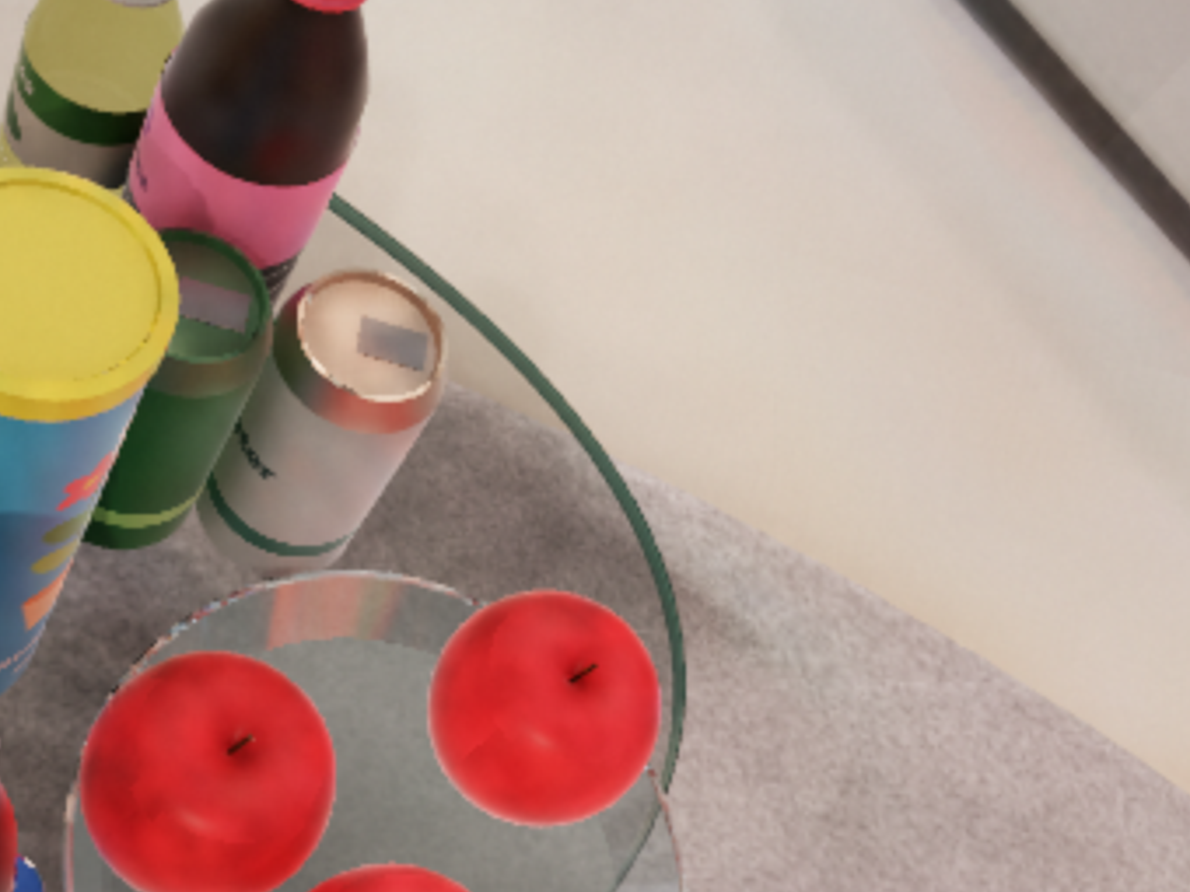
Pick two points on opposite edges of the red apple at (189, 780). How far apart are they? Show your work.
True size ≈ 7.4 cm
Edges: (80, 780), (336, 780)
Size in pixels = 336 - 80 = 256 px
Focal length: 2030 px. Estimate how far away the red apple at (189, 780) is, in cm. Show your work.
Depth = focal length × true size / size in pixels = 2030 × 7.4 / 256 = 58.7 cm
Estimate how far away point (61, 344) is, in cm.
48.7
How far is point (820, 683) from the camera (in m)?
1.249
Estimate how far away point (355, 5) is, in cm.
56.5
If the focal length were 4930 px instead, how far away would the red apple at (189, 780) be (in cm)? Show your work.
Depth = focal length × true size / size in pixels = 4930 × 7.4 / 256 = 142.5 cm
